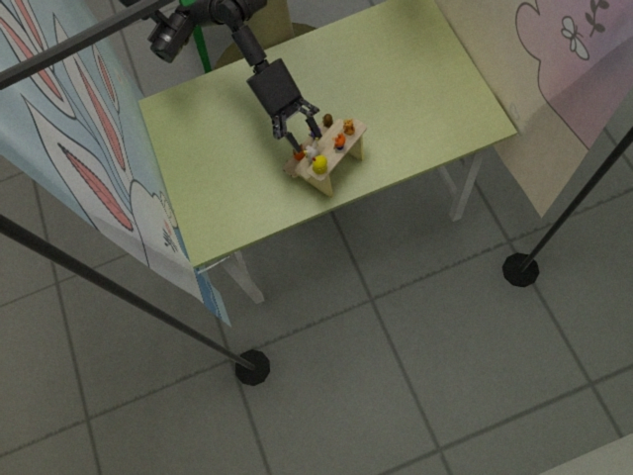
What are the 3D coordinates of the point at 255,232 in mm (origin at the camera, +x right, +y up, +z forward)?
(-170, 15, 1536)

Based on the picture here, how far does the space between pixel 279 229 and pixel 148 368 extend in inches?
39.95

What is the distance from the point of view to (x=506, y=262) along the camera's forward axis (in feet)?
7.078

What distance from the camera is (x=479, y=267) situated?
2175 mm

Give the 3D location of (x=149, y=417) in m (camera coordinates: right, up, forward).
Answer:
(-0.641, -0.691, 2.112)

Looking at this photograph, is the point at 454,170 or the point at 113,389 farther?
the point at 454,170

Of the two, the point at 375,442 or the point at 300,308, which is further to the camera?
the point at 300,308

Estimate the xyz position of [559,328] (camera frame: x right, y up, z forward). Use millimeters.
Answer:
(912, -340, 2062)

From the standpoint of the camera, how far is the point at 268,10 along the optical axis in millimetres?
1621

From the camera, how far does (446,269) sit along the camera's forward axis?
2.186 metres

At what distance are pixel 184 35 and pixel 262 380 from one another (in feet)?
4.206

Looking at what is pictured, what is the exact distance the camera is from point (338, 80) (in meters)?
1.680

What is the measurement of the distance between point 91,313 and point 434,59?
5.481 feet

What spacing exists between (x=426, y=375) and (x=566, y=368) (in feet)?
1.657

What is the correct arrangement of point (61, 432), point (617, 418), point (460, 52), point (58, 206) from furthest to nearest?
point (58, 206)
point (61, 432)
point (617, 418)
point (460, 52)

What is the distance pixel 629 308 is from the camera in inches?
81.09

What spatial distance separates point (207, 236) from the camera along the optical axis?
1.548 m

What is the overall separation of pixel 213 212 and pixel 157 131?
340 millimetres

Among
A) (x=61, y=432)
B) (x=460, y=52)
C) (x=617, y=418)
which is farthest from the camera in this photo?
(x=61, y=432)

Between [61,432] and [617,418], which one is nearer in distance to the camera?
[617,418]

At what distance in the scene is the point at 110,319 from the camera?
226.7 centimetres

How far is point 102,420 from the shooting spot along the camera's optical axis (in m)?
2.128

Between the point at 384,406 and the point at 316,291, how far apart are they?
51.0cm
